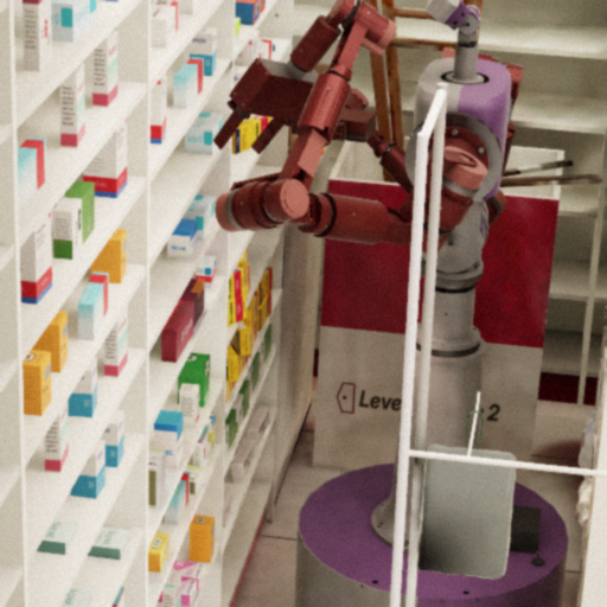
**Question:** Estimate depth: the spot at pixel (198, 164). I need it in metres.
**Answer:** about 3.28 m

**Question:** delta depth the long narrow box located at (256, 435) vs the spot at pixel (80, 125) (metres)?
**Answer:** about 1.73 m

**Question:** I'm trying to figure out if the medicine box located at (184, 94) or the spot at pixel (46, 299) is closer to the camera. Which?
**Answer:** the spot at pixel (46, 299)

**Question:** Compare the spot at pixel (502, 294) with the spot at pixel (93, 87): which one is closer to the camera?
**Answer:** the spot at pixel (93, 87)

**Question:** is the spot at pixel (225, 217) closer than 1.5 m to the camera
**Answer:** no

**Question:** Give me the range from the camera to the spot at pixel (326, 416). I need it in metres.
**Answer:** about 4.70 m

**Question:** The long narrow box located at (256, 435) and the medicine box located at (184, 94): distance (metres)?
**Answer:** about 1.28 m

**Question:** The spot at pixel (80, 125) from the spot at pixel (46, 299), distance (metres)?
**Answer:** about 0.25 m

